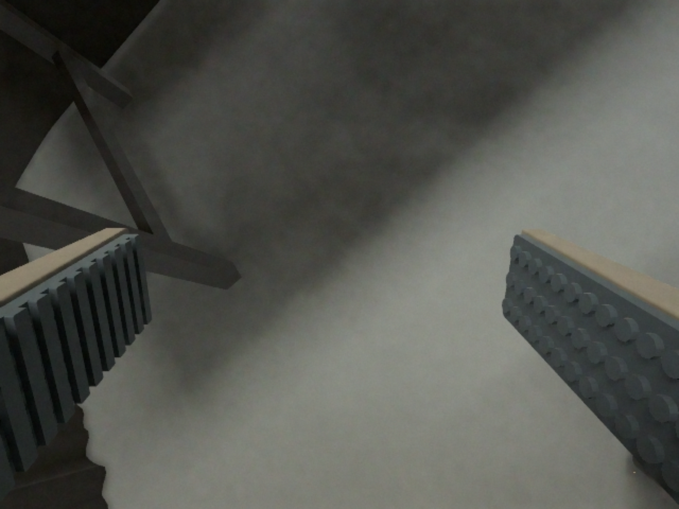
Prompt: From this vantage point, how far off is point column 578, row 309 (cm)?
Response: 6.5 cm.

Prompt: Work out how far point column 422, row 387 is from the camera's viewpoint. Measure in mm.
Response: 644 mm.

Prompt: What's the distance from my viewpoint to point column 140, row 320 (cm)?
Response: 8.2 cm.

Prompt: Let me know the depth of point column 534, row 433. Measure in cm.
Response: 58.0 cm.

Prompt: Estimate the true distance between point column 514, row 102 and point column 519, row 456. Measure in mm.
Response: 554 mm.

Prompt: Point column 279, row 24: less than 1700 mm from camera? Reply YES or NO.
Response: YES.

